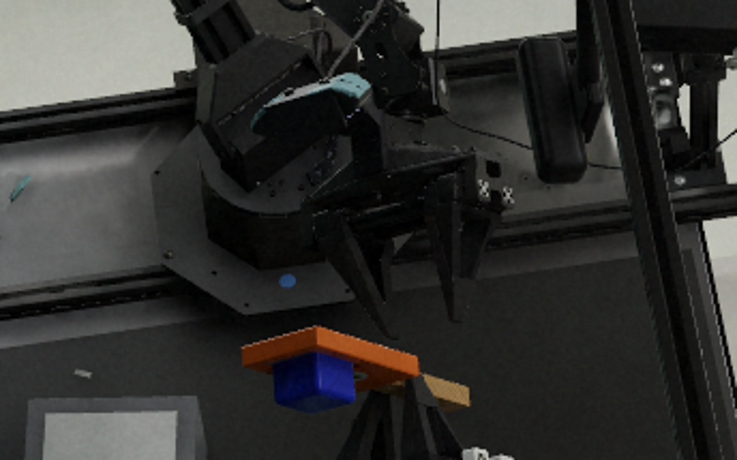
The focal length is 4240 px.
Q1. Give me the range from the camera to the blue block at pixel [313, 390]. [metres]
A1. 2.76

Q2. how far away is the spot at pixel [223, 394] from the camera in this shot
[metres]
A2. 3.31

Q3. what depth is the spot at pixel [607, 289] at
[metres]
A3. 3.34

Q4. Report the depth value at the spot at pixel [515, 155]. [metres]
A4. 3.42

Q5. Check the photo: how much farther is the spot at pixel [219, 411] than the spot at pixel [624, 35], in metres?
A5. 1.08

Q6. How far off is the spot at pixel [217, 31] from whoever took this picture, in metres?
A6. 3.22

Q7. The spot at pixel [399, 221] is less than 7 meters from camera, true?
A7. Yep

